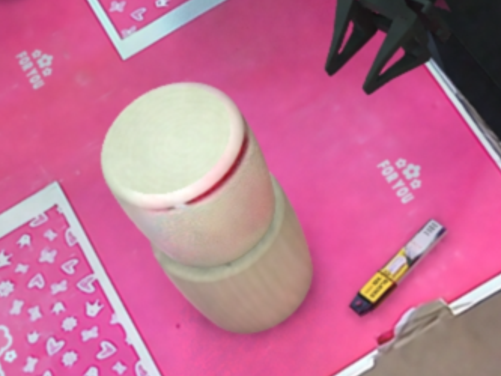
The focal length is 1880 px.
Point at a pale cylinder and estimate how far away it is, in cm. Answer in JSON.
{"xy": [200, 196], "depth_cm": 169.5}
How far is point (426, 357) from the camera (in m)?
1.857
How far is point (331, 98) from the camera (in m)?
2.039
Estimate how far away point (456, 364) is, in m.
1.844
